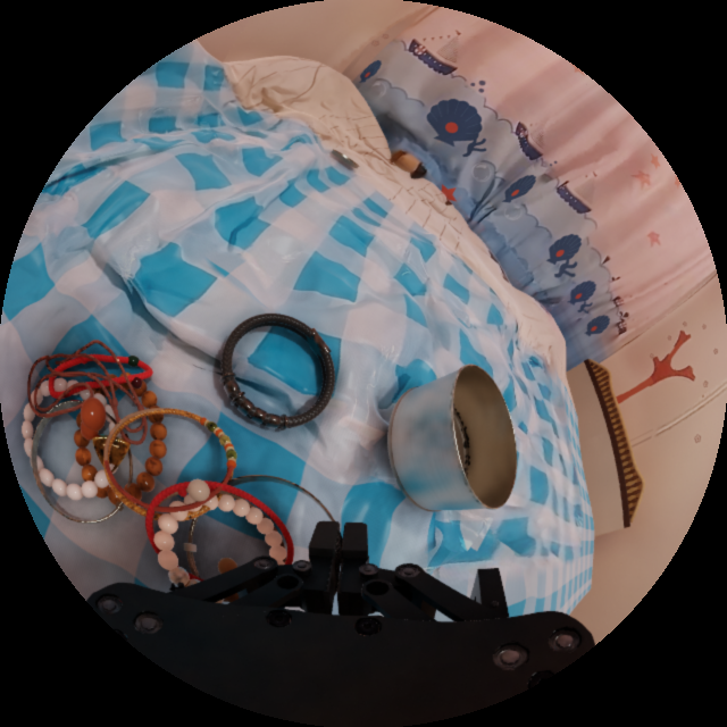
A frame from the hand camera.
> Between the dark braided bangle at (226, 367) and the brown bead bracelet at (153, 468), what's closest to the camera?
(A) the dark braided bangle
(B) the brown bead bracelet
B
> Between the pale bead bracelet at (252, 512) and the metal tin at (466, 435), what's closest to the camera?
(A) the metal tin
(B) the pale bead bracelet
B
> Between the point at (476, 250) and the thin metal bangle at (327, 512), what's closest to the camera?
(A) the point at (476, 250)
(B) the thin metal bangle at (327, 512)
B
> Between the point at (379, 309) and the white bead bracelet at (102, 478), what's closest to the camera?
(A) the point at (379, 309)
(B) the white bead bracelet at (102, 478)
B
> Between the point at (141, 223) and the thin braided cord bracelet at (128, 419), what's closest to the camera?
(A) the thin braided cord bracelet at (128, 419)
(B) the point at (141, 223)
A
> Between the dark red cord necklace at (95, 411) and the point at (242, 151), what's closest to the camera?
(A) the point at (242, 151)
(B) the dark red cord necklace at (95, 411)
B
